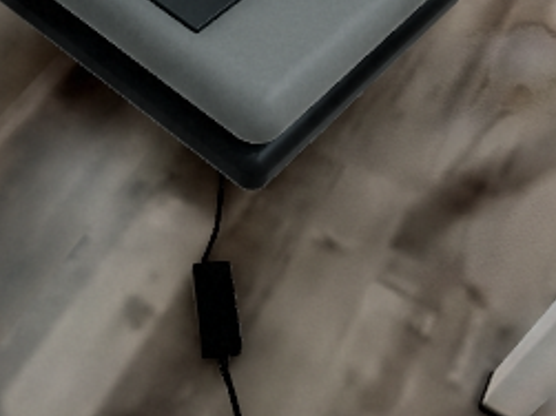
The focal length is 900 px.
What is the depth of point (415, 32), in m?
1.219
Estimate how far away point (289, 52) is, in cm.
102.6
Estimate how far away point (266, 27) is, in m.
1.043
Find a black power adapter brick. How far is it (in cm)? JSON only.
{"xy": [213, 295], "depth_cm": 103.6}
